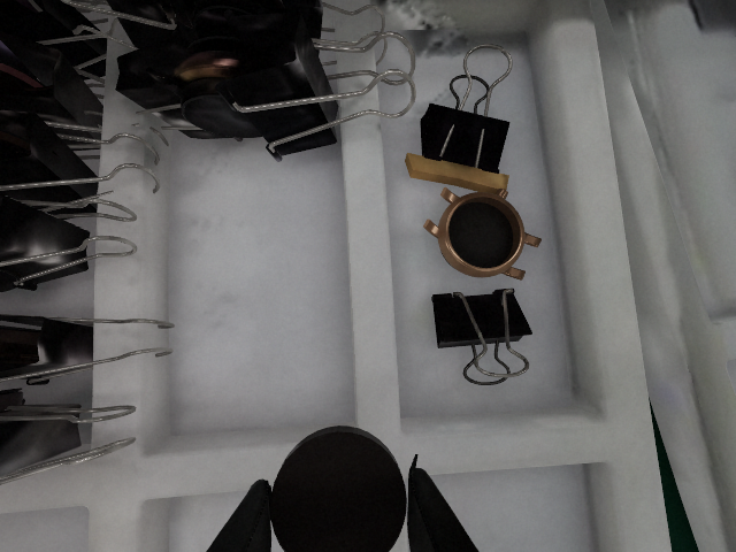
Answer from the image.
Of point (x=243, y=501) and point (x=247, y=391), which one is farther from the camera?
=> Point (x=247, y=391).
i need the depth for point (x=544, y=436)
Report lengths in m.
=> 0.148 m.
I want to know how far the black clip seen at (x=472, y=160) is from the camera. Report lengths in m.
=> 0.177 m.
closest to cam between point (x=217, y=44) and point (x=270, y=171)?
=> Point (x=217, y=44).
